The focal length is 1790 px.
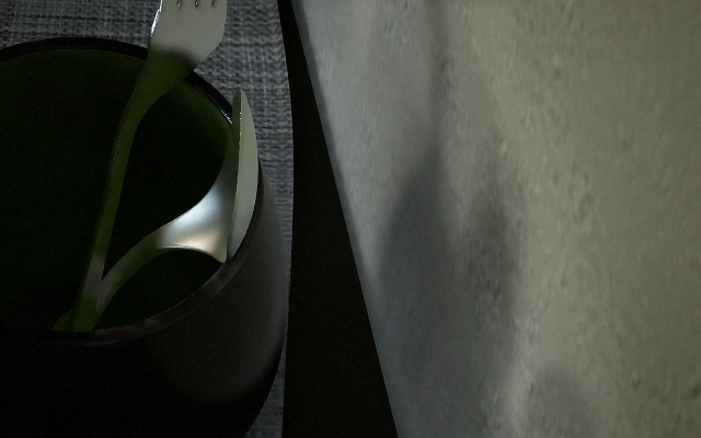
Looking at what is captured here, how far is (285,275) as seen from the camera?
1.462ft

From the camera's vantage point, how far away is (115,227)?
0.51 m

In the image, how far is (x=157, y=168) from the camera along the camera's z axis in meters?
0.49

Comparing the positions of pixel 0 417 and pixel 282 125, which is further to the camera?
pixel 282 125

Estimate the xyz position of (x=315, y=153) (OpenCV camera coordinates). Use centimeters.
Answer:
(-1.1, -2.1, 56.6)

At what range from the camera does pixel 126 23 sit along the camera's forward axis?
1.915 feet

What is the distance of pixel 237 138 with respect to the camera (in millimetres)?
404

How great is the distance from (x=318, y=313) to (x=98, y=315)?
0.292 ft

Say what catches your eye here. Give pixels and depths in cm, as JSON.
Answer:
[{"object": "silver spoon", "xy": [219, 226], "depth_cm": 41.3}, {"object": "silver fork", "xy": [172, 49], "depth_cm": 42.0}]

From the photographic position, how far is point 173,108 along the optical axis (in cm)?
45.7

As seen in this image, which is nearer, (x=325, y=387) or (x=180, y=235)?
(x=180, y=235)

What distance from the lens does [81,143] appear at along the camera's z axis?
485 mm

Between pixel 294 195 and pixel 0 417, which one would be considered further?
pixel 294 195

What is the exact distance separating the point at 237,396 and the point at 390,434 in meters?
0.09

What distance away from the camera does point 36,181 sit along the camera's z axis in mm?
494

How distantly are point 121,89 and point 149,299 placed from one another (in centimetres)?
8.1

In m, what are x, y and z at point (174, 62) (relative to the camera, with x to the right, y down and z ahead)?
(-0.042, -0.037, 0.424)
